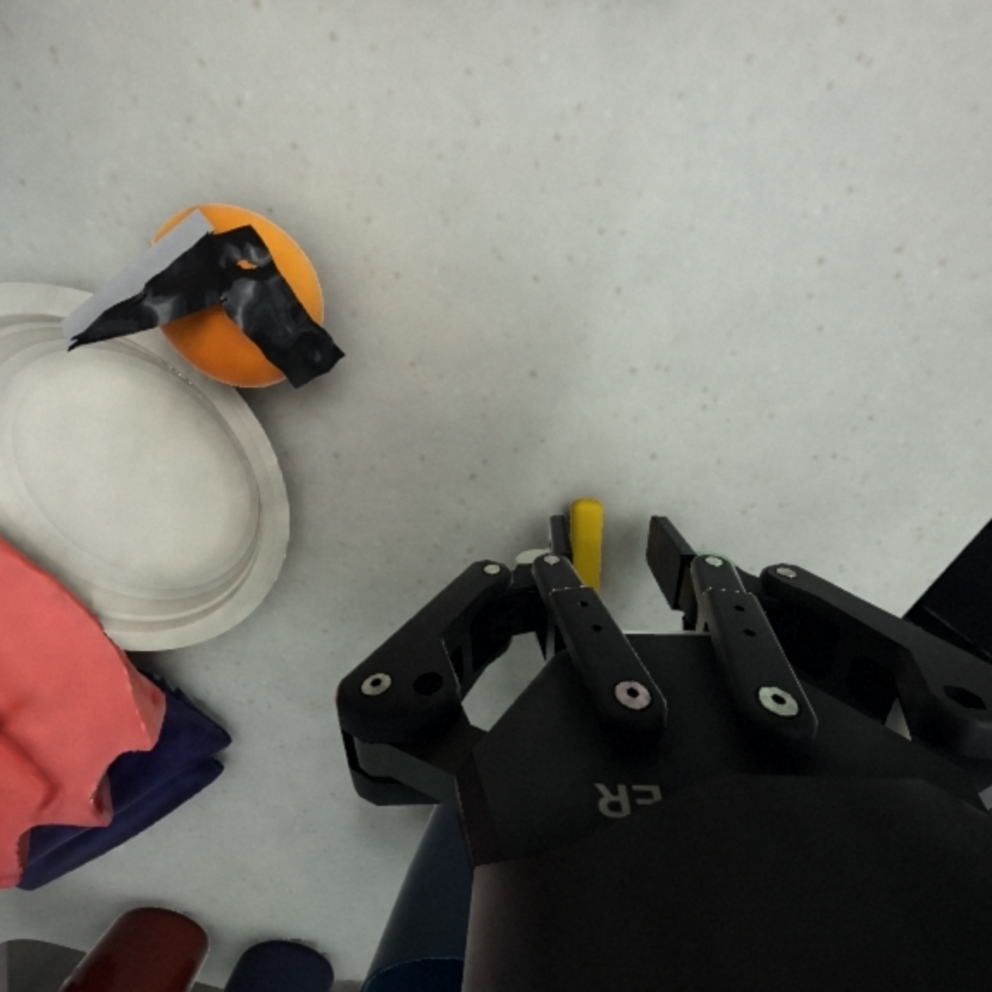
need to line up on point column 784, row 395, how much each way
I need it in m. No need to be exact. right by 0.07; up by 0.06
